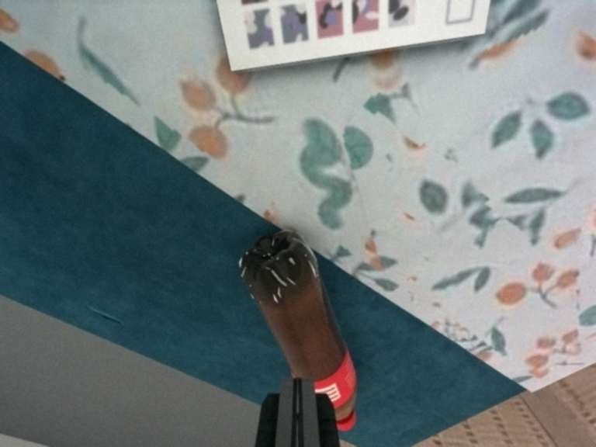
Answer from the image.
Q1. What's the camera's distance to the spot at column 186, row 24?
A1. 0.152 m

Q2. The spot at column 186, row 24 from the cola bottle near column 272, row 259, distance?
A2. 0.153 m

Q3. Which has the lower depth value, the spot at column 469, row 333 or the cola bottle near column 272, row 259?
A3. the cola bottle near column 272, row 259

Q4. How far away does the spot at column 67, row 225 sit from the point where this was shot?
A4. 0.217 m

